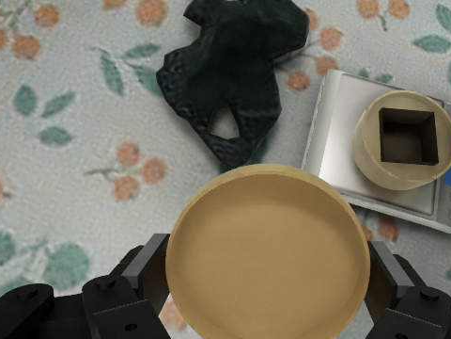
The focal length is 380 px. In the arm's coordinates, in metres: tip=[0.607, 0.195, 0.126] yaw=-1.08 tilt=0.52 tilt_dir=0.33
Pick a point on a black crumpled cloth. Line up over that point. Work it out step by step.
Black crumpled cloth: at (244, 61)
Spot straight below the gripper: (251, 269)
Error right in the picture ≈ -0.013 m
Error up in the picture ≈ 0.161 m
Picture right, in the arm's axes = (cos(yaw), sin(yaw)) = (cos(-1.08), sin(-1.08)) = (0.471, -0.882)
Picture up, in the arm's axes = (-sin(yaw), cos(yaw)) = (0.882, 0.471)
Move = error right × picture right + error up × picture up = -0.013 × (0.471, -0.882) + 0.161 × (0.882, 0.471) = (0.136, 0.087) m
Target = tip + move = (0.607, 0.195) + (0.136, 0.087) = (0.743, 0.282) m
Distance to move = √(0.136² + 0.087²) = 0.161 m
Lined up before moving (within 0.02 m)? 0.161 ≥ 0.02, so no
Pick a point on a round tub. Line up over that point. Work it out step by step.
Round tub: at (407, 153)
Spot straight below the gripper: (251, 269)
Error right in the picture ≈ 0.110 m
Error up in the picture ≈ 0.085 m
Picture right, in the arm's axes = (cos(yaw), sin(yaw)) = (cos(-1.08), sin(-1.08)) = (0.471, -0.882)
Picture up, in the arm's axes = (-sin(yaw), cos(yaw)) = (0.882, 0.471)
Move = error right × picture right + error up × picture up = 0.110 × (0.471, -0.882) + 0.085 × (0.882, 0.471) = (0.127, -0.057) m
Target = tip + move = (0.607, 0.195) + (0.127, -0.057) = (0.734, 0.138) m
Distance to move = √(0.127² + (-0.057)²) = 0.139 m
Lined up before moving (within 0.02 m)? 0.139 ≥ 0.02, so no
